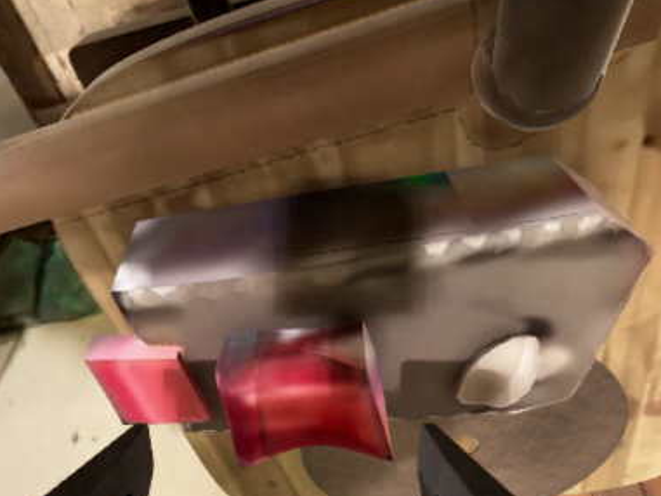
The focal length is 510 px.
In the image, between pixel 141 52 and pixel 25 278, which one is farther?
pixel 25 278

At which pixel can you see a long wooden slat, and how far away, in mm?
[396, 80], 148 mm

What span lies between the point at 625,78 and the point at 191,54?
141 millimetres

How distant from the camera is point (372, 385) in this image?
14.5 cm

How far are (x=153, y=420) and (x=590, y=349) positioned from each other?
15.9cm

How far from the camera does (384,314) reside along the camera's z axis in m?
0.165

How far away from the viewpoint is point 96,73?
0.352m

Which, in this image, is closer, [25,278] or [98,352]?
[98,352]

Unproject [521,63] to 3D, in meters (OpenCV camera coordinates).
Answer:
(0.044, -0.043, 0.120)

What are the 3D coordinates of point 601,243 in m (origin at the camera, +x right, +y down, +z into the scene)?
(0.080, -0.001, 0.155)

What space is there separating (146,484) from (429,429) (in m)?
0.066

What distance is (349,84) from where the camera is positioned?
14.8 cm

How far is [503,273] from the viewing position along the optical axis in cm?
16.0

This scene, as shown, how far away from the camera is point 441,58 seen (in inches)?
5.71

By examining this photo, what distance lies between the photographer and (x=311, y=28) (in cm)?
15.5

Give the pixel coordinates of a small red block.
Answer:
(340,408)

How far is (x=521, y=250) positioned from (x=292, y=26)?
97mm

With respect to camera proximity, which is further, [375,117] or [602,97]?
[602,97]

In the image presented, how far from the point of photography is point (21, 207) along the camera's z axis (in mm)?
166
